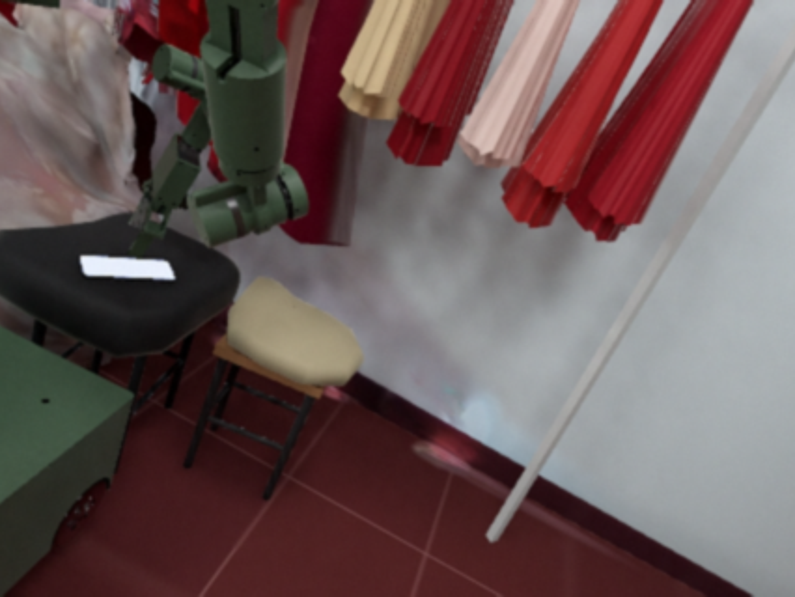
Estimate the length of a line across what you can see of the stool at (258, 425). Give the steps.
Actual span: about 22.0 cm
Endpoints: (205, 399), (295, 443)
Span in pixels = sqrt((295 - 205)^2 + (443 - 399)^2) = 100 px
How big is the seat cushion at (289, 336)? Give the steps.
Actual span: about 29.8 cm
Endpoints: (235, 302), (352, 375)
Span in pixels = sqrt((352 - 235)^2 + (375 - 302)^2) = 138 px
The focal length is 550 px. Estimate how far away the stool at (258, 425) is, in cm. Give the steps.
Distance = focal length * actual span / span in pixels = 550 * 22.0 / 100 = 121.0 cm
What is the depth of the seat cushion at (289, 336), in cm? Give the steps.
Distance = focal length * actual span / span in pixels = 550 * 29.8 / 138 = 118.8 cm
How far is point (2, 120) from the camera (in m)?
1.104
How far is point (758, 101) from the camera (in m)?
1.073
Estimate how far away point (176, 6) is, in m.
1.014
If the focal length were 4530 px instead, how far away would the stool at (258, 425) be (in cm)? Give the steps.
Distance = focal length * actual span / span in pixels = 4530 * 22.0 / 100 = 996.6 cm
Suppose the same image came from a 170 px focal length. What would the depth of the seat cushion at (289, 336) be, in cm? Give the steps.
Distance = focal length * actual span / span in pixels = 170 * 29.8 / 138 = 36.7 cm
